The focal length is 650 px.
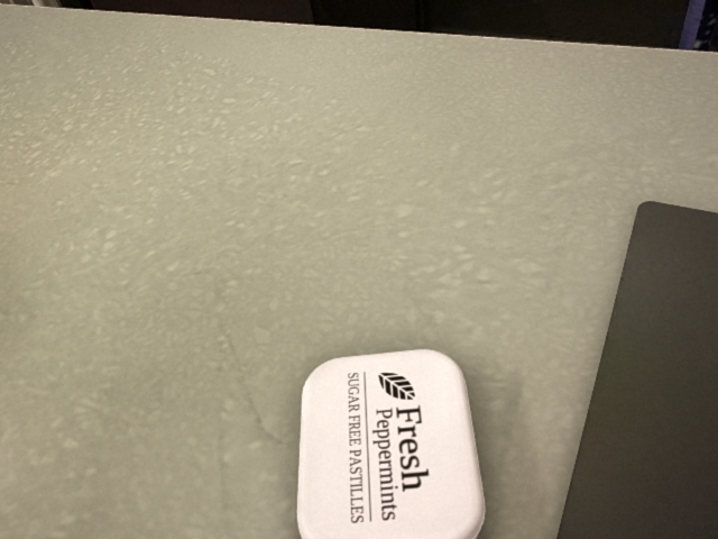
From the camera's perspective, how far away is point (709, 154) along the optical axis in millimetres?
264

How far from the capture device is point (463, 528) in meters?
0.161

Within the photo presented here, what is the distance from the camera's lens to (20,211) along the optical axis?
0.987ft

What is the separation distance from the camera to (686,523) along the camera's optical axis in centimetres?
16.7

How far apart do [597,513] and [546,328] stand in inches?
2.52

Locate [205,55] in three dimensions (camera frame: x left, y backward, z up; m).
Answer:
(0.089, -0.380, 0.125)

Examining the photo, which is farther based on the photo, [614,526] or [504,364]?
[504,364]

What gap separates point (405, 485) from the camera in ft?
0.559

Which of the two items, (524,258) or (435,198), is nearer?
(524,258)

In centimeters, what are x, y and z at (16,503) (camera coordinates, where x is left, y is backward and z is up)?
(10.5, -20.0, -7.2)

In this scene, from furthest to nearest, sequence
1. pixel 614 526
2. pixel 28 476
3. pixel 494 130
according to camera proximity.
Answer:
pixel 494 130
pixel 28 476
pixel 614 526

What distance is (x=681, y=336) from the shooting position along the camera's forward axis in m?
0.205

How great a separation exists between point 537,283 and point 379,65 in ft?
0.557

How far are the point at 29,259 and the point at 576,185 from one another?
23.0 centimetres

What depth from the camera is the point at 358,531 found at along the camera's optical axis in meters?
0.164

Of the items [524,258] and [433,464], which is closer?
[433,464]

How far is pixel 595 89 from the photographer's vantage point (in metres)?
0.305

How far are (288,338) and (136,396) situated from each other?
55mm

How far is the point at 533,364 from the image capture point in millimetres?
209

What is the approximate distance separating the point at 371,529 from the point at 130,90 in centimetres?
29.1

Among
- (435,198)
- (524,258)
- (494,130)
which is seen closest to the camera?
(524,258)

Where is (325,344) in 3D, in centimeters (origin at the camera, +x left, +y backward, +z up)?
(1.1, -22.5, -2.6)

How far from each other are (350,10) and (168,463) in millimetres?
1257
